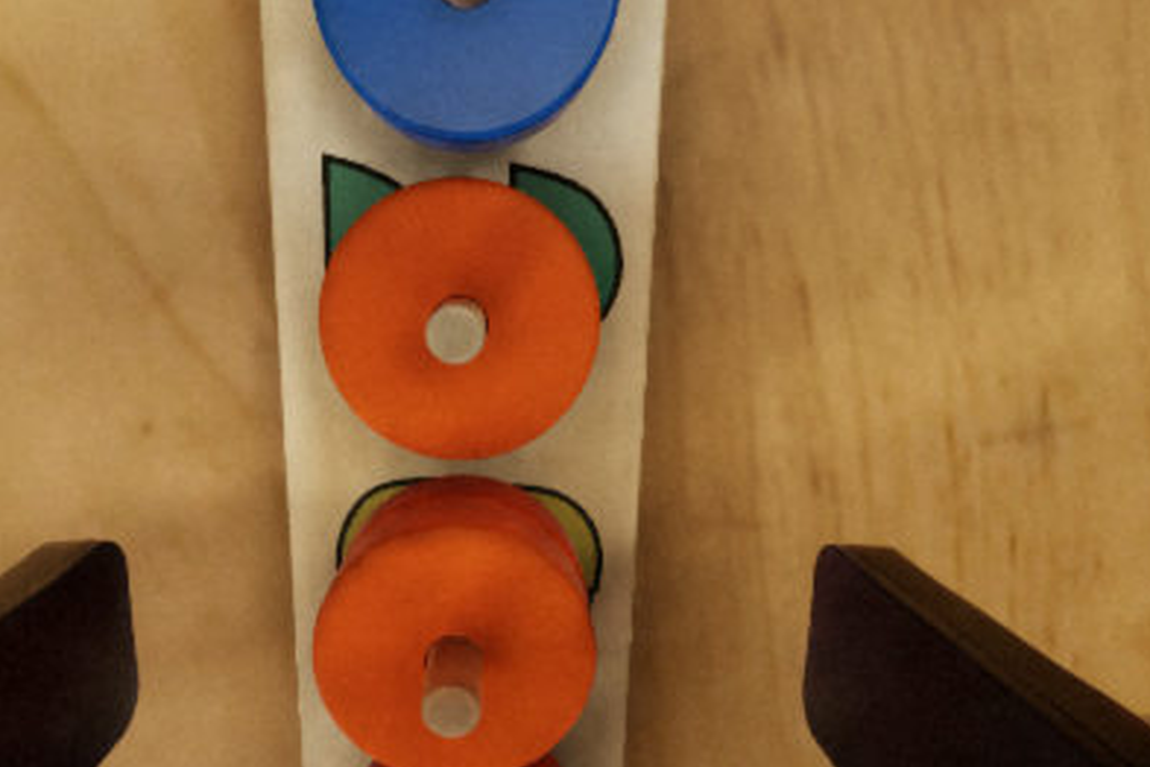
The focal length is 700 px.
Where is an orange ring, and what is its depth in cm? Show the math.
Position in the image: (539, 689)
Opposite edges: (313, 641), (596, 641)
Apparent span = 596 − 313 = 283 px
Physical span ≈ 3.6 cm
Depth = focal length × physical span / apparent span = 700 × 3.6 / 283 = 8.9 cm
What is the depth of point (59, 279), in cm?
11.1
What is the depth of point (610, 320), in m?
0.10
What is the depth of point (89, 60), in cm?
10.4
